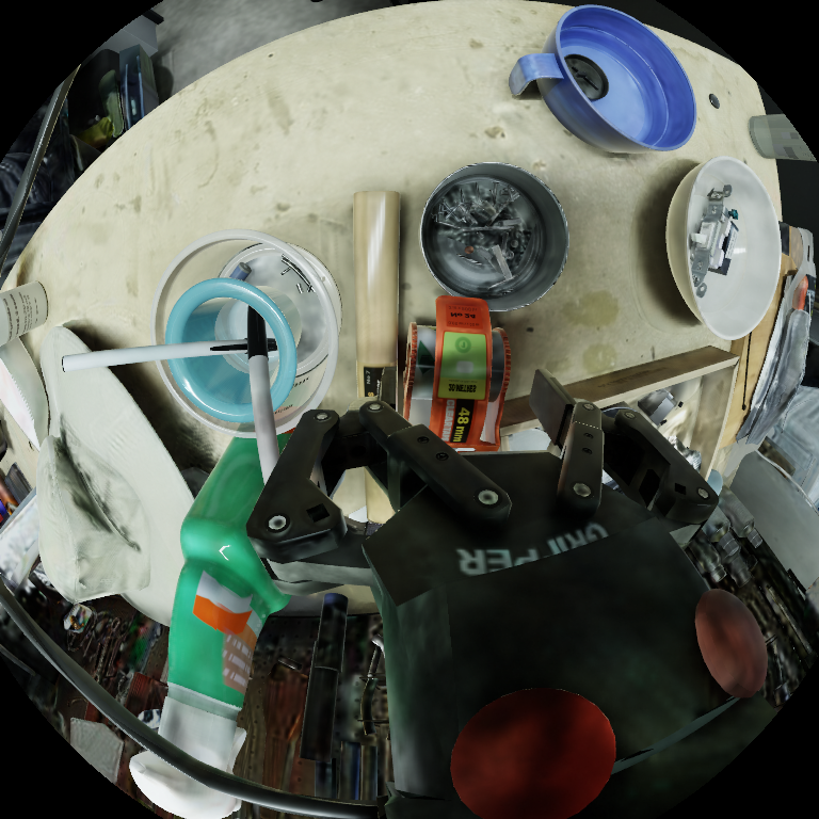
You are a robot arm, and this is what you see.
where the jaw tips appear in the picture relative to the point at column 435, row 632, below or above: above
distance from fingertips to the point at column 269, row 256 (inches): 5.7
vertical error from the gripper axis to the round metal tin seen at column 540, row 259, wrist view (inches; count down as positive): -2.4
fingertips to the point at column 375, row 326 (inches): 2.5
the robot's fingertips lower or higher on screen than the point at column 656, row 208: lower
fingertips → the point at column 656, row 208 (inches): 8.2
